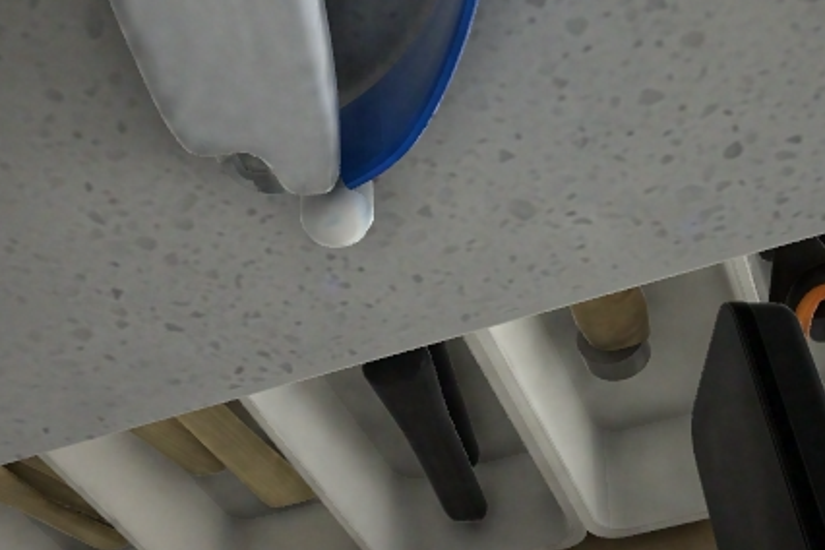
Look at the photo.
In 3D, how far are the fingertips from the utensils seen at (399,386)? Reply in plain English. It measures 33.3cm.
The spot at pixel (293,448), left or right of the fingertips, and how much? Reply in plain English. About 3.0cm to the left, I think.
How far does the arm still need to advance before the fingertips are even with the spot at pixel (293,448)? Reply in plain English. Looks like 19.4cm.
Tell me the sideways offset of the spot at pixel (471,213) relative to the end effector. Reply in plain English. 2.2cm to the right.
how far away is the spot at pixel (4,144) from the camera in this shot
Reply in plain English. Around 21.1cm.
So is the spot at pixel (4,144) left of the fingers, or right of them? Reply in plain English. It's left for the spot at pixel (4,144).
